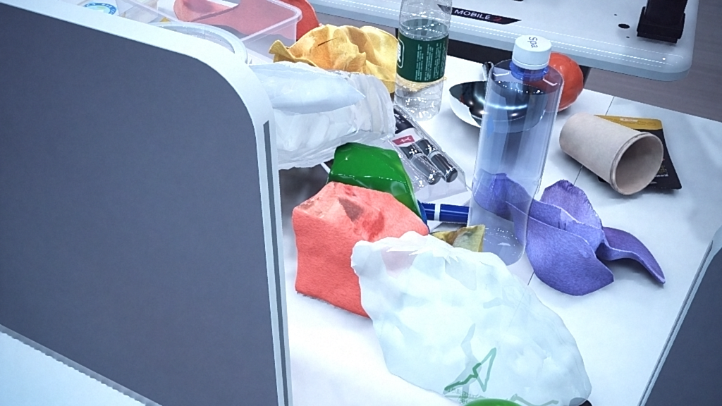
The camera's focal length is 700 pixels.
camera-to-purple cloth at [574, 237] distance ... 25.0in
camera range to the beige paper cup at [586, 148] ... 31.1in
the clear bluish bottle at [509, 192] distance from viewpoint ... 25.0in
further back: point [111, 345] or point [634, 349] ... point [634, 349]
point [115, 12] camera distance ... 42.3in
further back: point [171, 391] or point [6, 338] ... point [6, 338]
